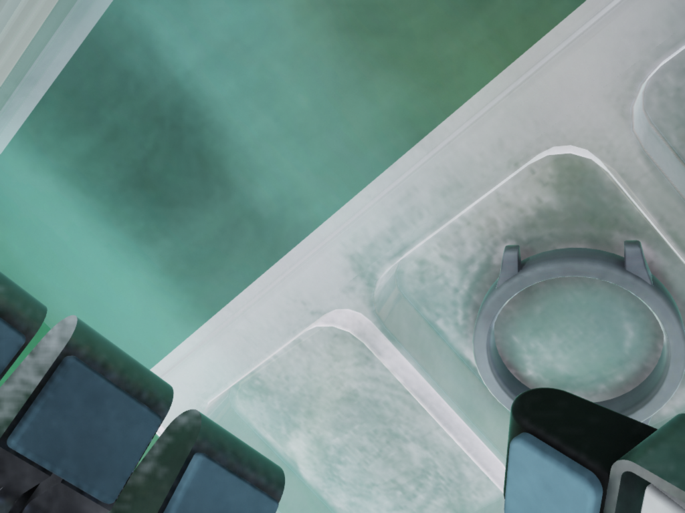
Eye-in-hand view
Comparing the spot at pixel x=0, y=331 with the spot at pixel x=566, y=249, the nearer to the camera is the spot at pixel x=0, y=331.
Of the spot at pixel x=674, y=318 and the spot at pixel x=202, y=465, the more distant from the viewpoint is the spot at pixel x=674, y=318.
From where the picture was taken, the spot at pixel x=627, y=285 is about 16.5 cm away.
